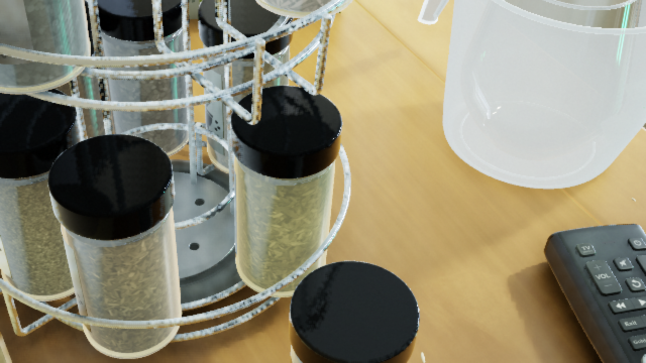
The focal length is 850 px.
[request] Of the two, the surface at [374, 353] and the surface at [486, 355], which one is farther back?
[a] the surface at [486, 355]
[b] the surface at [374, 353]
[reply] a
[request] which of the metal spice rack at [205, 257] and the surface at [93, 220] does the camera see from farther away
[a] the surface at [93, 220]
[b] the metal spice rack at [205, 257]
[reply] b
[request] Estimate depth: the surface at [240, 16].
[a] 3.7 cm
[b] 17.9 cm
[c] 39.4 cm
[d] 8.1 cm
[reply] c
